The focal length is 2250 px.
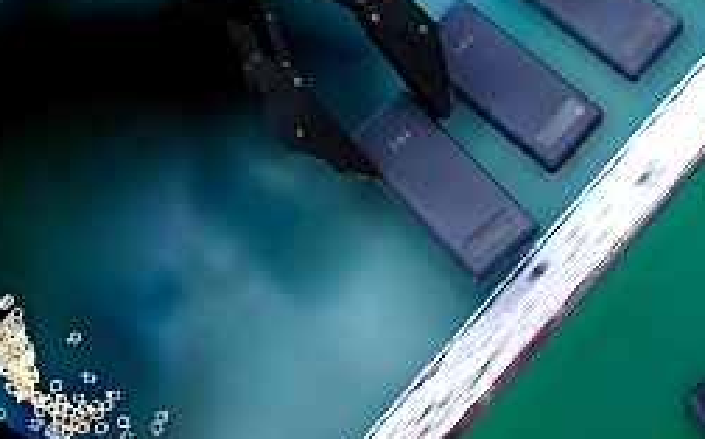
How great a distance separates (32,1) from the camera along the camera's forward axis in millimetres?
1353

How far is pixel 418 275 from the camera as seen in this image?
4.244ft

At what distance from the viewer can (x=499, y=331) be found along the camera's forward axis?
1280mm

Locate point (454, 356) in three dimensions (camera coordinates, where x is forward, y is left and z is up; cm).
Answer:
(127.6, -5.8, -7.8)

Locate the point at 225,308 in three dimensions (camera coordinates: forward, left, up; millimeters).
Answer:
(1289, 73, -51)

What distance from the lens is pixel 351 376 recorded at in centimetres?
127.5

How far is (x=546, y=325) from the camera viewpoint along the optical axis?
1.28 m

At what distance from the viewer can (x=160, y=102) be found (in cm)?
133.1

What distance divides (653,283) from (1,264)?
0.38 meters

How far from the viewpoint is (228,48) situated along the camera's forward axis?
4.399 feet

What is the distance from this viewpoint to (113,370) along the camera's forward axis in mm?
1279

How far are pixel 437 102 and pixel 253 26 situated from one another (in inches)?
4.38

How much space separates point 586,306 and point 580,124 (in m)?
0.11

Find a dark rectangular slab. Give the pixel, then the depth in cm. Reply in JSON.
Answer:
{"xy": [474, 202], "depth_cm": 124.9}

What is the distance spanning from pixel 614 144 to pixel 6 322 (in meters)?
0.37
